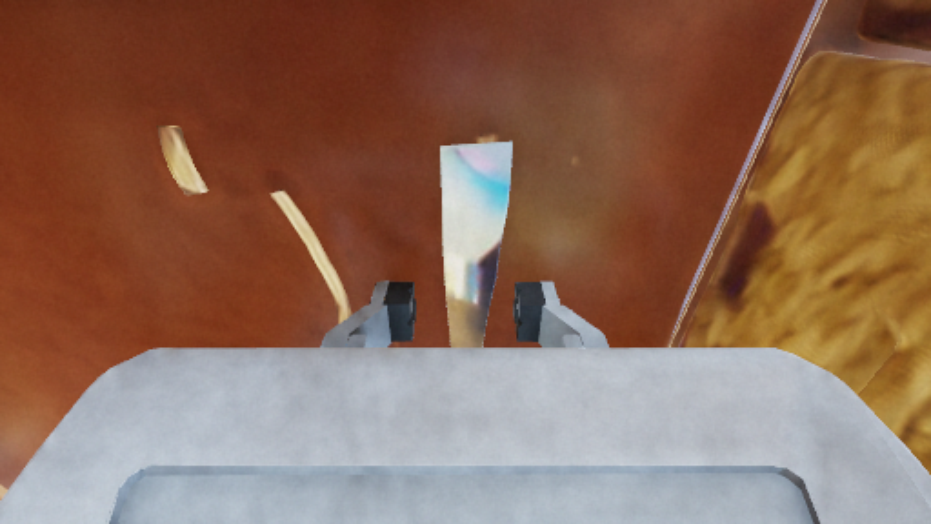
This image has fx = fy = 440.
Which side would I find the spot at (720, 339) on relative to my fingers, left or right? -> right
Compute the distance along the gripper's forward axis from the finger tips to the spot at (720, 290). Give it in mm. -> 127 millimetres
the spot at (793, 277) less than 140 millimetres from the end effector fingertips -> no
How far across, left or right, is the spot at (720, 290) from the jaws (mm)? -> right: 194 millimetres
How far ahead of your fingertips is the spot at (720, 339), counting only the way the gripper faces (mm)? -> 104 millimetres
